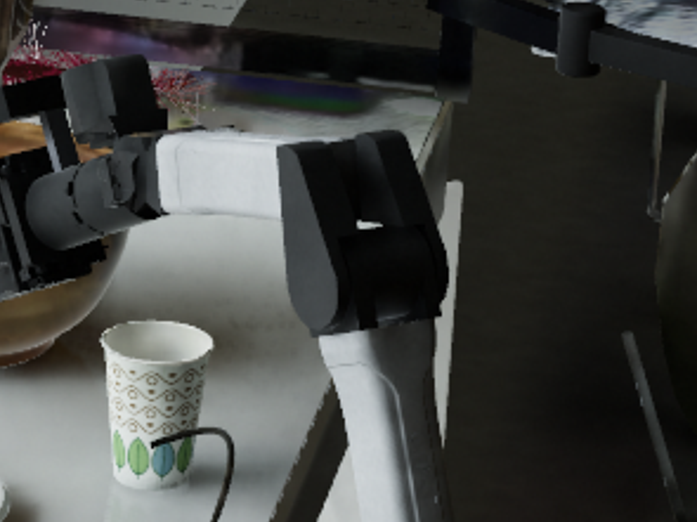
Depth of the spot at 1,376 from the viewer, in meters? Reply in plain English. Estimated at 3.40 m.
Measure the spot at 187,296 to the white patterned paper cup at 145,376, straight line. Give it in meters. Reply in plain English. Around 0.45 m, point to point.
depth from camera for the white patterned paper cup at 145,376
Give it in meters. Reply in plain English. Depth: 3.15 m.
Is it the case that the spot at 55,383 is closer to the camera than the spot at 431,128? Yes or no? yes
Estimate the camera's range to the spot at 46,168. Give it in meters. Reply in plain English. Close to 3.05 m.
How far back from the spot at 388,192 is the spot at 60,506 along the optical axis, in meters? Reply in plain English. Something like 0.42 m.
